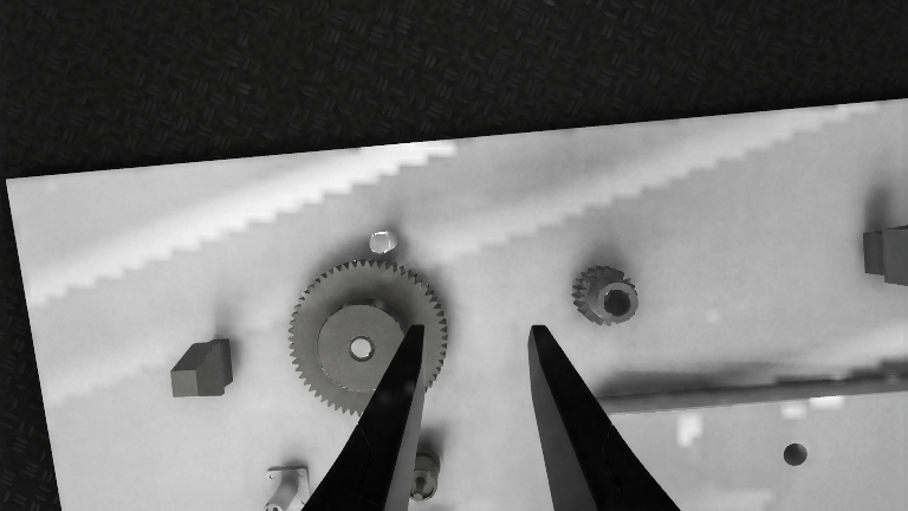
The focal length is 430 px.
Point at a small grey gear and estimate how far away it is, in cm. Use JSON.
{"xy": [590, 283], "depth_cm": 16.5}
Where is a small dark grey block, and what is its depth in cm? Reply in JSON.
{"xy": [199, 372], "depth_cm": 15.6}
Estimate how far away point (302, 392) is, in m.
0.181
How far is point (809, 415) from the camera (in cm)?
16.5
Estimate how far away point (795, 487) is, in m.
0.168
